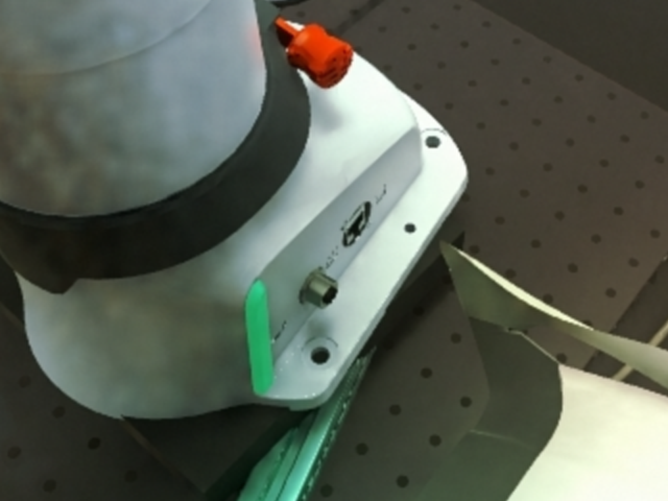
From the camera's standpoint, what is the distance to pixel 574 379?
11.18 inches

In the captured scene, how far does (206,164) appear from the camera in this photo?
0.31 meters

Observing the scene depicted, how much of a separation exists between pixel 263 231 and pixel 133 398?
0.10 meters

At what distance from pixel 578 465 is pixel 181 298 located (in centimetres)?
17.1

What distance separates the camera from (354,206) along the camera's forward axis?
1.343 feet

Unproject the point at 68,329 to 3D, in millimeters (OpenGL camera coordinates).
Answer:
(-103, -30, -386)

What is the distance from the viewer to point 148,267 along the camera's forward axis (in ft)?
1.10

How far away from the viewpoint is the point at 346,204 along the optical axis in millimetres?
400

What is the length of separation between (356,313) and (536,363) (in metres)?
0.15

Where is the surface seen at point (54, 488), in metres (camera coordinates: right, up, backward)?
(-0.125, -0.108, -0.458)

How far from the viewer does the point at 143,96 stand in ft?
0.89

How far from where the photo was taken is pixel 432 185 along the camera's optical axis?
18.39 inches

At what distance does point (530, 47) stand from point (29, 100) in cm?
40.6

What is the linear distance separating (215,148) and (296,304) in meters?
0.11

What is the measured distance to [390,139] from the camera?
1.354 feet

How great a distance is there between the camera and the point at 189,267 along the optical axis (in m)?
0.35

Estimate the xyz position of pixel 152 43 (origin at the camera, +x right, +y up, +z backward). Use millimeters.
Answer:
(-49, 57, -258)
